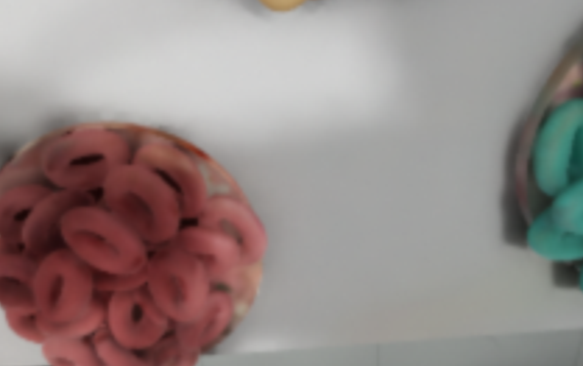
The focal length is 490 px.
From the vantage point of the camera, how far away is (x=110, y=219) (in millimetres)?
132

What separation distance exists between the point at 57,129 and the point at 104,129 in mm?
18

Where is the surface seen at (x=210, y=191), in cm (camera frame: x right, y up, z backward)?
(-2.8, -0.3, -15.2)

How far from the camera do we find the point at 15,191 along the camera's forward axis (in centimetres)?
13.4

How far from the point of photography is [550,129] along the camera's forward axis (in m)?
0.16

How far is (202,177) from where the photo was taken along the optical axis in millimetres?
145

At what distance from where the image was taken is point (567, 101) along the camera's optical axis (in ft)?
0.51

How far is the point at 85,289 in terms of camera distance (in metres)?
0.13

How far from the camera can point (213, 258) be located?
5.75 inches

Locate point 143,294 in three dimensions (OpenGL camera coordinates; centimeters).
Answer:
(-4.9, -3.6, -14.9)

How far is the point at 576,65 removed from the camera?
15.6cm
